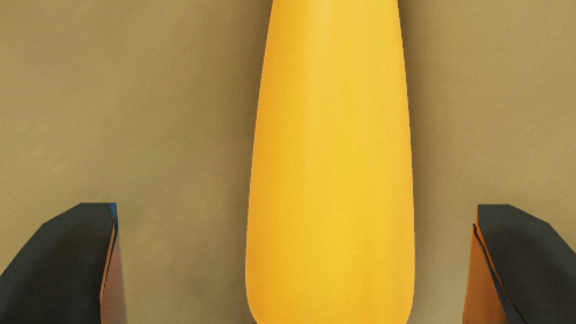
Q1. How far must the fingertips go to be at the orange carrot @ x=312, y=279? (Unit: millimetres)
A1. 8 mm

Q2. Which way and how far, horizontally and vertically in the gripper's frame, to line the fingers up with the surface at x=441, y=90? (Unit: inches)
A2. right 1.1 in; up 0.7 in

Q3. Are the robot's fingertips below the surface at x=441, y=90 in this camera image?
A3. yes

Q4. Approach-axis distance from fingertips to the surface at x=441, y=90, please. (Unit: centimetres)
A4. 3.5 cm

